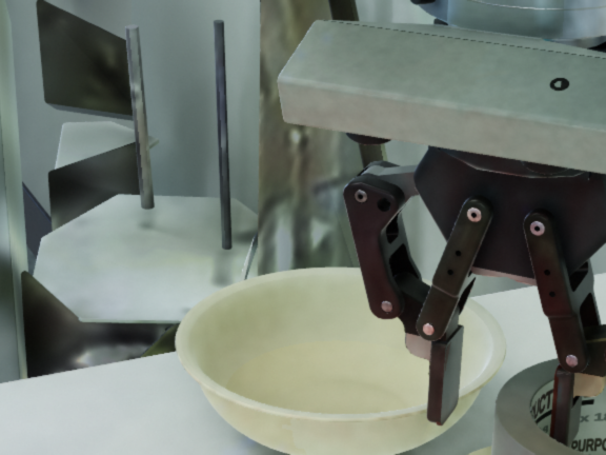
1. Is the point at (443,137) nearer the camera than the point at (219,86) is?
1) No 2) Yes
2
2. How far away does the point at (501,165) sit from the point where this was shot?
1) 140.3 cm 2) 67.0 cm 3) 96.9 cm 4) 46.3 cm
2
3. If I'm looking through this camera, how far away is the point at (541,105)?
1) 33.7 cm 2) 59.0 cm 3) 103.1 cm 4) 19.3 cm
2
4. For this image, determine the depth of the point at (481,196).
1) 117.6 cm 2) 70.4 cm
2
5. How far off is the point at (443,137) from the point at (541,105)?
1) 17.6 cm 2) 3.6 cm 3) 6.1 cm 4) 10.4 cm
2
